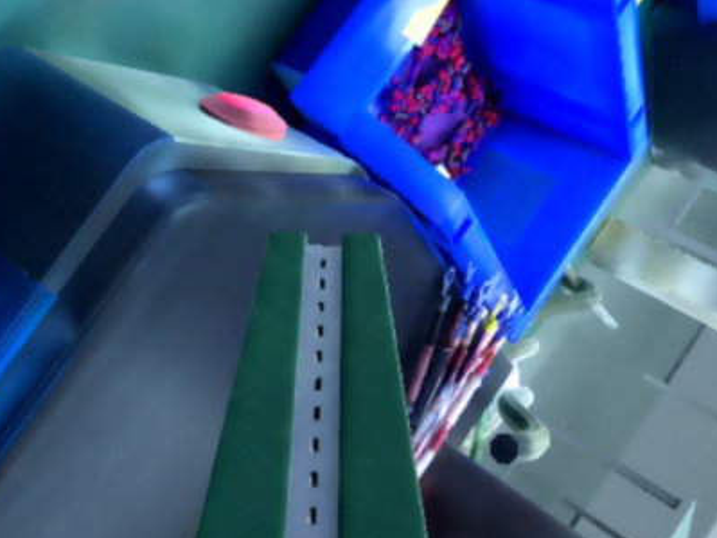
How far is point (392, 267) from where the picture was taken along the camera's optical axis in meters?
0.32

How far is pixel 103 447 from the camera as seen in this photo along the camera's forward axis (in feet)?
0.79

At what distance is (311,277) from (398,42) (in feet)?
0.72

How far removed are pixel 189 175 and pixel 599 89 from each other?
23.6 centimetres

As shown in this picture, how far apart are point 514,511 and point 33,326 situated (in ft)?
0.79

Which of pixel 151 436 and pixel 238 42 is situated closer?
pixel 151 436

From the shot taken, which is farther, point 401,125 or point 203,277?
point 401,125

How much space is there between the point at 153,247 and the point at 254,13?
0.14m

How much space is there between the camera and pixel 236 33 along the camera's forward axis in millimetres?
323

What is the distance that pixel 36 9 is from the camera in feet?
0.84

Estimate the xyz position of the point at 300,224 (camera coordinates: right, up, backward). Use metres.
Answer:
(-0.017, 0.013, -0.263)

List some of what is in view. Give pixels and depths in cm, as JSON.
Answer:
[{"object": "crimped wire", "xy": [442, 308], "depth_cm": 35.8}]

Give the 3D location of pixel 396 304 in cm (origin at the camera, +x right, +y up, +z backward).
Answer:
(1.4, -1.4, -34.0)

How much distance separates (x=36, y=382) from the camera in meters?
0.21

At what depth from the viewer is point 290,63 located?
1.114 feet

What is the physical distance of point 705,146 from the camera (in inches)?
28.73

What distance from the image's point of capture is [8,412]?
8.31 inches
